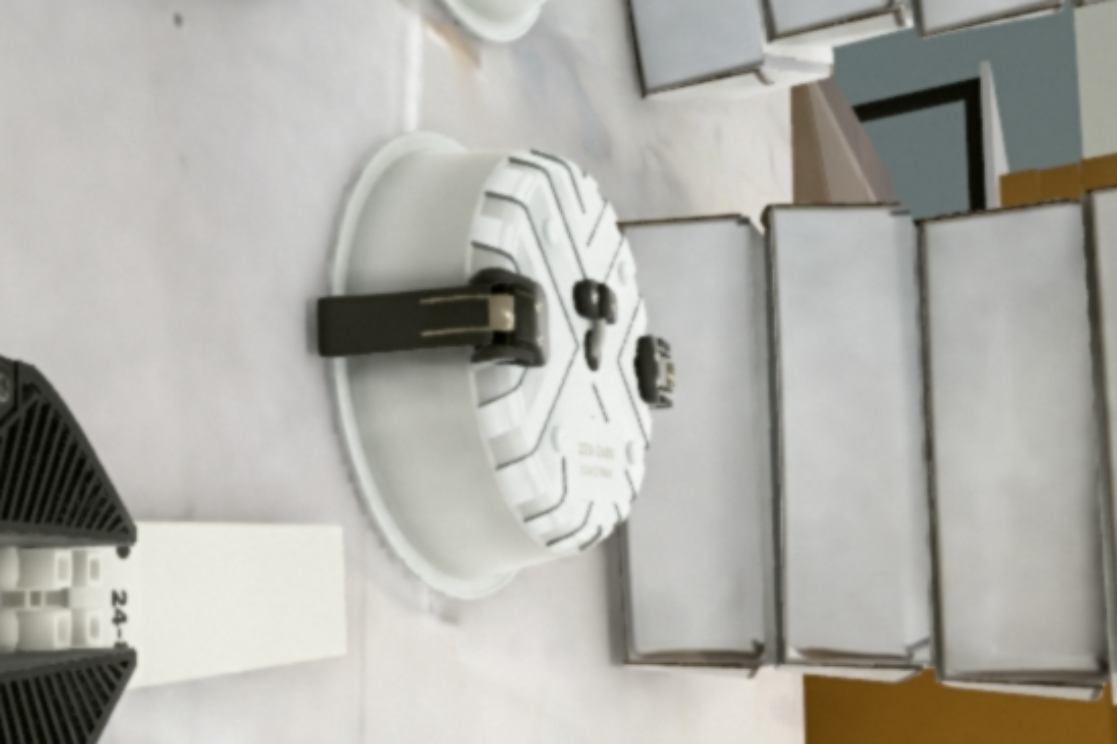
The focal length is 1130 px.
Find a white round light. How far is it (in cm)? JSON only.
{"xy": [520, 402], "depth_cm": 32.6}
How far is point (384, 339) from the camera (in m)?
0.320
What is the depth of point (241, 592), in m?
0.266
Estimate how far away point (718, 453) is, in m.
0.502
